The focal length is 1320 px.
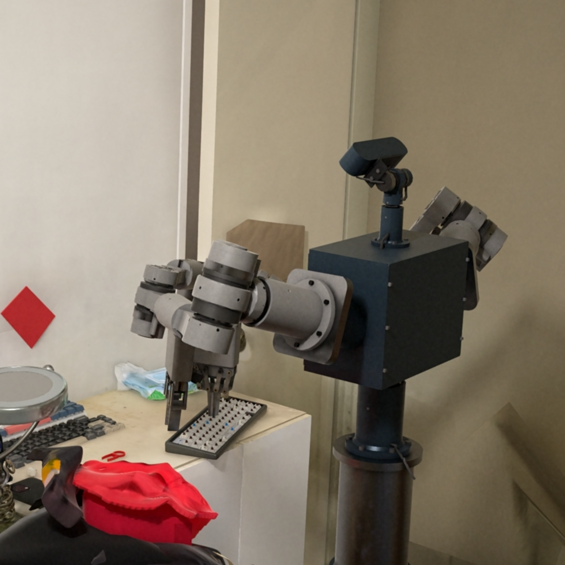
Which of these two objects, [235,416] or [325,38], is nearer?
[235,416]

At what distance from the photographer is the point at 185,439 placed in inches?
107.28

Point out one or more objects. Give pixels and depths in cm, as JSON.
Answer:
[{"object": "crumpled red fabric", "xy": [134, 500], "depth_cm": 209.2}, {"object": "partly assembled keyboard", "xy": [233, 419], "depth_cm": 284.4}, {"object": "tissue", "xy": [125, 374], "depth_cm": 306.5}]

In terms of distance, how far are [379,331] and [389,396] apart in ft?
0.617

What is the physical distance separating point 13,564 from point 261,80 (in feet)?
5.237

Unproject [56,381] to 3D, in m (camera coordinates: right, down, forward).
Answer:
(-0.385, 0.168, 2.255)

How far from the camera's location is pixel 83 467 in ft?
7.249

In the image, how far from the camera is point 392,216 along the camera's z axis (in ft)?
7.449

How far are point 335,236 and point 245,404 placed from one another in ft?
2.742

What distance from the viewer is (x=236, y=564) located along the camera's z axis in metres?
2.824

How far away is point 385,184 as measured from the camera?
7.372ft

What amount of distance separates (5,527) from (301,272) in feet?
2.208

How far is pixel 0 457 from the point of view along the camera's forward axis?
2.269 m

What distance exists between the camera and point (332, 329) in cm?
211.6

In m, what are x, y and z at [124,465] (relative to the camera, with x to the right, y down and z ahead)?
(-0.268, 0.310, 2.238)

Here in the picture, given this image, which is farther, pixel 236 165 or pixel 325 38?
pixel 325 38

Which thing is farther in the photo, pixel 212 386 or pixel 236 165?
pixel 236 165

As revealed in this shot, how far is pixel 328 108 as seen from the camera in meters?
3.516
